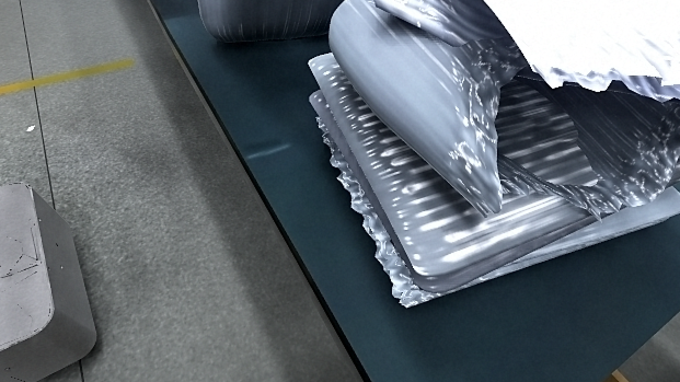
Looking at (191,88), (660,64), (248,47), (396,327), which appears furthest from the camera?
(191,88)

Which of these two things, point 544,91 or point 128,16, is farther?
point 128,16

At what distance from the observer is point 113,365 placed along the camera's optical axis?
3.157 feet

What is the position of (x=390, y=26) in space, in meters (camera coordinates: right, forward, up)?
(0.030, 0.212, 0.094)

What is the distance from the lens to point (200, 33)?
0.51m

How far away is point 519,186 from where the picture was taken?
20.6 cm

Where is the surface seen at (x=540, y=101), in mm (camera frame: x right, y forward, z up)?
(153, 270, 67)

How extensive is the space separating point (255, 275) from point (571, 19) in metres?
1.11

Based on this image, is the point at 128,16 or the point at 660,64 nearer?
the point at 660,64

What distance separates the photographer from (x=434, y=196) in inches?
8.25

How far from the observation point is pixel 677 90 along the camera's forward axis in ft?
0.42

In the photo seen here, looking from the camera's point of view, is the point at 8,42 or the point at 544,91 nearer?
the point at 544,91

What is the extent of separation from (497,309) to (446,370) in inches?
2.54

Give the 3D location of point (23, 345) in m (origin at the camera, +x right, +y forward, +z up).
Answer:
(-0.675, 0.785, -0.334)

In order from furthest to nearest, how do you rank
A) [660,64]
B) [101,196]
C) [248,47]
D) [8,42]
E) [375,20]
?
[8,42] > [101,196] > [248,47] > [375,20] > [660,64]

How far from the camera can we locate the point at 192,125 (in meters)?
1.58

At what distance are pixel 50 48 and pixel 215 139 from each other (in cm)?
113.4

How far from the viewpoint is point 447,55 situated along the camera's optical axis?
0.19 meters

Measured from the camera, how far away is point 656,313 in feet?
0.87

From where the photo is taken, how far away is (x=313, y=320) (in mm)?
1047

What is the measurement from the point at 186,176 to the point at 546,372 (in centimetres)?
137.4

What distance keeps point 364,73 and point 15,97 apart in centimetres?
206.4

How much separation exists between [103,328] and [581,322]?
1177 mm
